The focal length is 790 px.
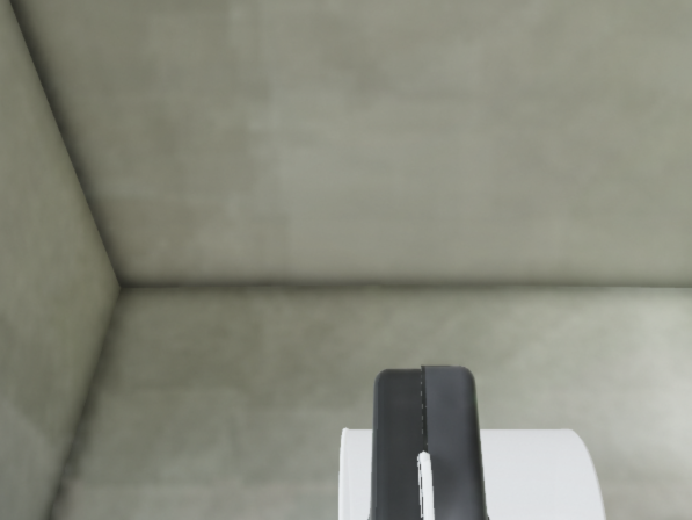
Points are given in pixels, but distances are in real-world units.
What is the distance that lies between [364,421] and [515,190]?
74 mm

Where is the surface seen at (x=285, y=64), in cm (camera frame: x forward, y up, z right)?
(18.8, 4.6, -1.4)

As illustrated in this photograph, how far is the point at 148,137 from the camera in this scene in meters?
0.205

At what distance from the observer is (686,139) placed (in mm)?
199

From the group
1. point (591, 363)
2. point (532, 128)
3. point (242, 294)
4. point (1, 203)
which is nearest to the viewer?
point (1, 203)

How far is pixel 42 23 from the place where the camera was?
0.603ft

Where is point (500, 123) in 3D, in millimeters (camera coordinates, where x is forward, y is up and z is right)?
(198, 34, 39)

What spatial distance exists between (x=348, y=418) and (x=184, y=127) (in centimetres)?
8.6

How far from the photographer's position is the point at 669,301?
235mm

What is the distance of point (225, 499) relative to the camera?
193 millimetres

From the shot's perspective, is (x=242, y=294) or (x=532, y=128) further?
(x=242, y=294)

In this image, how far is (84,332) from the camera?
0.708 ft

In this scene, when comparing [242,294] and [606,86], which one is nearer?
[606,86]

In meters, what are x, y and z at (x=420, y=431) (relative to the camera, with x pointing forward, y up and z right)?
(0.091, -0.020, 0.009)

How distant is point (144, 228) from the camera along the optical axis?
0.748 feet

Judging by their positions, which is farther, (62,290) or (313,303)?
(313,303)

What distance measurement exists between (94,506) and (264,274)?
0.081 meters

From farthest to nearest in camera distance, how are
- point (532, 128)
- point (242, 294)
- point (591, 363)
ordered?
point (242, 294) → point (591, 363) → point (532, 128)

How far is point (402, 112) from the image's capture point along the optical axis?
19.7 centimetres

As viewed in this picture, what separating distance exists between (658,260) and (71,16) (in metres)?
0.171

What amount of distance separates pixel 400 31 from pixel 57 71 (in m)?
0.082

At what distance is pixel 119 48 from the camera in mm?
187

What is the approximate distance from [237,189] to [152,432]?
0.222ft
